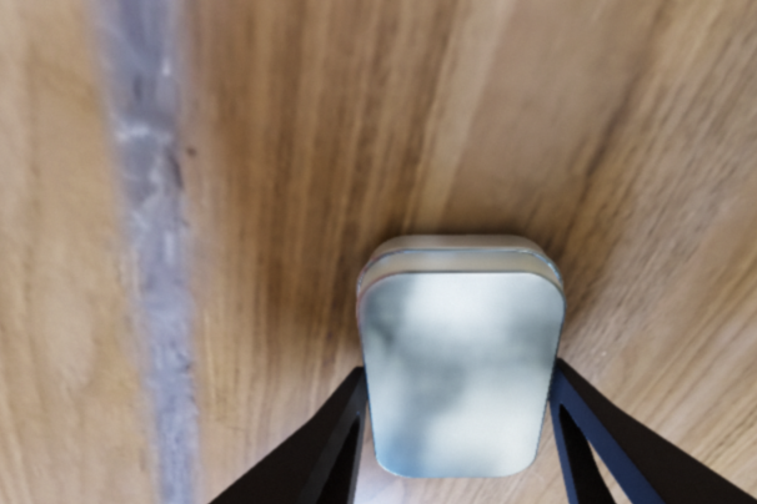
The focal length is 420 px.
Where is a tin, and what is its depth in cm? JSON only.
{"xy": [454, 327], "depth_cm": 12.3}
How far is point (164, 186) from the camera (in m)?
0.12
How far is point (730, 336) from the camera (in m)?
0.15
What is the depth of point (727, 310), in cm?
14.7
